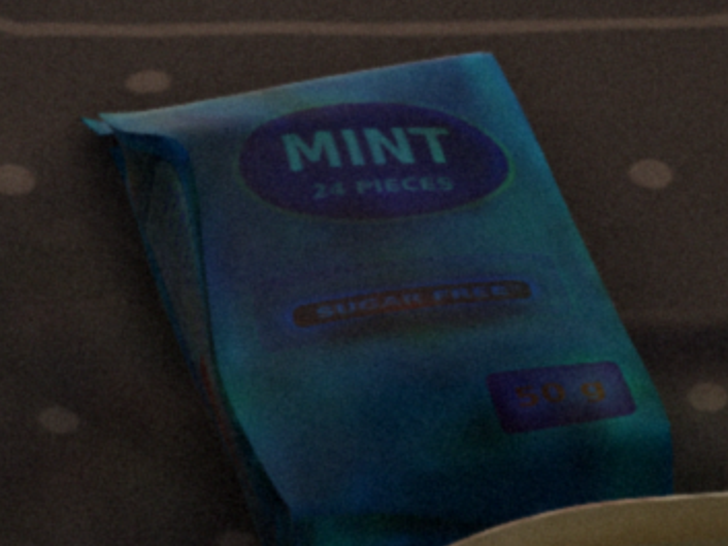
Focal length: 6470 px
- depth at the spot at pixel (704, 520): 4 feet.
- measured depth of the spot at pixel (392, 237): 4 feet.
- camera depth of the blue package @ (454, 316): 4 feet.
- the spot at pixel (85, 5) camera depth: 4 feet.
